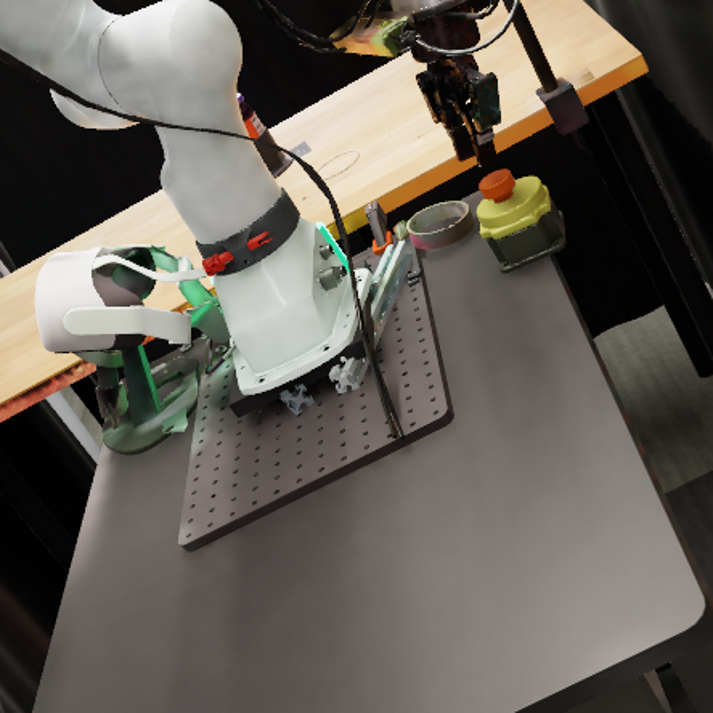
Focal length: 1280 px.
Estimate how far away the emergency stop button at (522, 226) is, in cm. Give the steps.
True size: about 10.9 cm
Opposite edges: (495, 172), (539, 259)
Size in pixels = sqrt((539 - 495)^2 + (259 - 172)^2) = 97 px
Distance = focal length * true size / size in pixels = 1280 * 10.9 / 97 = 143.8 cm
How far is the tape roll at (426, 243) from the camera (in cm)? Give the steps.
True size: about 8.1 cm
Opposite edges: (411, 239), (470, 210)
Size in pixels = sqrt((470 - 411)^2 + (239 - 210)^2) = 66 px
Distance = focal length * true size / size in pixels = 1280 * 8.1 / 66 = 157.1 cm
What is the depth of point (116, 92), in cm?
131.1
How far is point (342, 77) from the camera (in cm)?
257.9
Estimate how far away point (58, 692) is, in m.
1.185
